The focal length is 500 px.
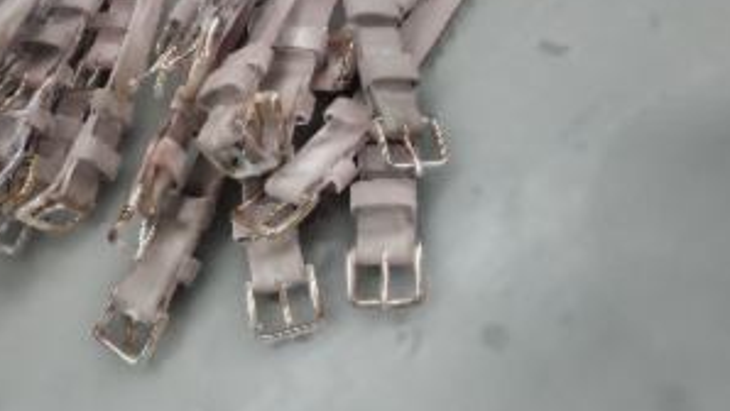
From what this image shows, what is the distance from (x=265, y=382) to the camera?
171 millimetres

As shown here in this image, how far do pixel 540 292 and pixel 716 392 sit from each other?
5.1 cm

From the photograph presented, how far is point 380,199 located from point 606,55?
102 millimetres

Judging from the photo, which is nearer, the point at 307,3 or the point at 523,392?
the point at 523,392

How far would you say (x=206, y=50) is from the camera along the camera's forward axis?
0.528 feet

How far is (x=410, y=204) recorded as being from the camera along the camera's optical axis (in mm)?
171

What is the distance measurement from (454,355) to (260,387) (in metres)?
0.067

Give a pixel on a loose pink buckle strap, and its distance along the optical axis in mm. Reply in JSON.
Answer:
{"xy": [113, 103], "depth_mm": 207}

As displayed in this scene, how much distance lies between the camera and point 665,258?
0.166 metres

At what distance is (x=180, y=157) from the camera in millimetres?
176

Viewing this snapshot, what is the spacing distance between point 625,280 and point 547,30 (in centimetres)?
10.0

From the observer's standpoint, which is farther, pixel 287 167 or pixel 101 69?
pixel 101 69

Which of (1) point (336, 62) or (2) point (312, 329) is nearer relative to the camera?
(2) point (312, 329)

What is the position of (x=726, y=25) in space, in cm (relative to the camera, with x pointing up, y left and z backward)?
(6.4, -12.6, -19.1)

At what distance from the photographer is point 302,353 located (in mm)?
173

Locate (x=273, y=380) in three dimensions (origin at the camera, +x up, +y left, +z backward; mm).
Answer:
(-61, 33, -171)

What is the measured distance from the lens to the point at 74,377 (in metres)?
0.184

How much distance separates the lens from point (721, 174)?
6.78 inches
